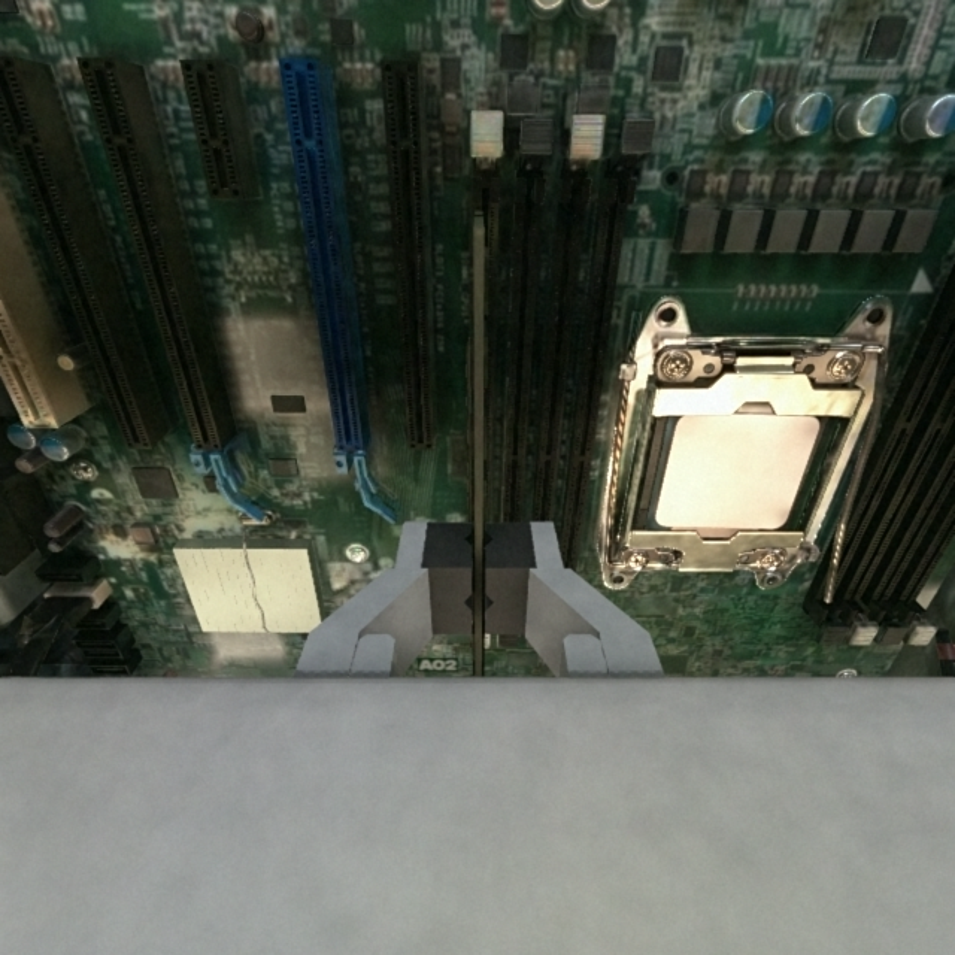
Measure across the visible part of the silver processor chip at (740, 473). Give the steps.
True span ≈ 4.5 cm
Endpoints: (659, 456), (798, 486)
Apparent span = √((798 − 659)² + (486 − 456)²) = 142 px
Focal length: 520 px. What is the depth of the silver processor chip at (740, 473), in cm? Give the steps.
Depth = focal length × true span / apparent span = 520 × 4.5 / 142 = 16.5 cm
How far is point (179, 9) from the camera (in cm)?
11.1
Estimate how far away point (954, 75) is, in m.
0.12
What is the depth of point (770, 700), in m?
0.06
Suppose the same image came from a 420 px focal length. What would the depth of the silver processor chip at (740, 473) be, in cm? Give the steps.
Depth = focal length × true span / apparent span = 420 × 4.5 / 142 = 13.3 cm
